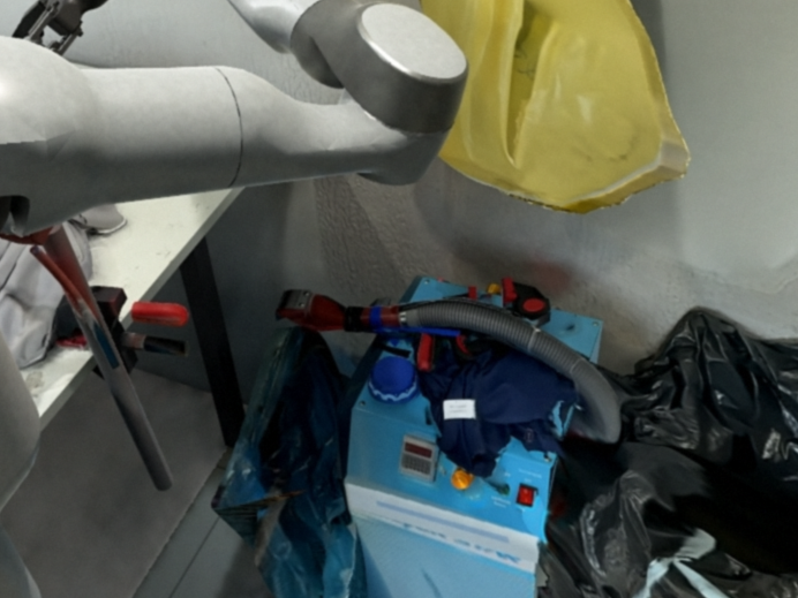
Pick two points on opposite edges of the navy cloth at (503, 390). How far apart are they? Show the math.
Physical size ≈ 18.4 cm
Opposite edges: (431, 413), (560, 373)
Apparent size = sqrt((560 - 431)^2 + (413 - 373)^2) = 135 px
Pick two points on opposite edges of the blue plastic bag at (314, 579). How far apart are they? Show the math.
Physical size ≈ 15.9 cm
Opposite edges: (271, 593), (365, 564)
Apparent size = sqrt((365 - 271)^2 + (593 - 564)^2) = 98 px
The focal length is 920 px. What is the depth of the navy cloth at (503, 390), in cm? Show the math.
Distance = focal length * physical size / apparent size = 920 * 18.4 / 135 = 125.4 cm
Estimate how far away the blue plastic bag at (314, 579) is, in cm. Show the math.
Distance = focal length * physical size / apparent size = 920 * 15.9 / 98 = 149.3 cm
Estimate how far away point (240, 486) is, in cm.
146.9
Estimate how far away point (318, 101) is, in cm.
140.0
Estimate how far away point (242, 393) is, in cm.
204.7
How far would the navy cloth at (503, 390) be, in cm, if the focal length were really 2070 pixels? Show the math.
Distance = focal length * physical size / apparent size = 2070 * 18.4 / 135 = 282.1 cm
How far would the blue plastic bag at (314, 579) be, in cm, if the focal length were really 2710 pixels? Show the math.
Distance = focal length * physical size / apparent size = 2710 * 15.9 / 98 = 439.7 cm
